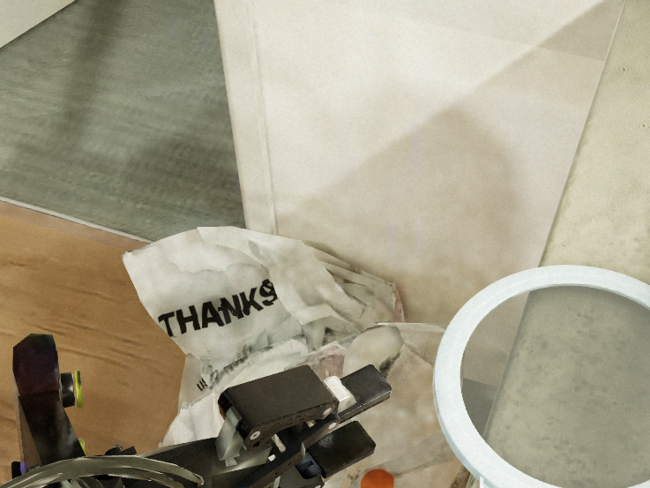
Tell me the distance between the light blue round kitchenware located at [546, 360] and the spot at pixel [638, 296]. Use m. Leave out the unit.
=> 0.08
Quick one: the light blue round kitchenware located at [546, 360] or the spot at pixel [586, 8], which is farther out from the camera?
=> spot at pixel [586, 8]
Find the depth of the spot at pixel [638, 296]. Use m. Leave out the unit.
=> 0.79
If I'm looking through this camera, how far away is the spot at pixel [63, 244]? Use m. Leave out the unit.
=> 1.96
Is the spot at pixel [377, 73] nearer than 2 metres to the camera or not?
=> yes
Taking the spot at pixel [310, 340] as the closer one, how much farther is the spot at pixel [40, 142]? Use m. Leave out the unit.
=> 0.68
Say the depth of the spot at pixel [226, 198]. Use m. Leave out the unit.
=> 2.01
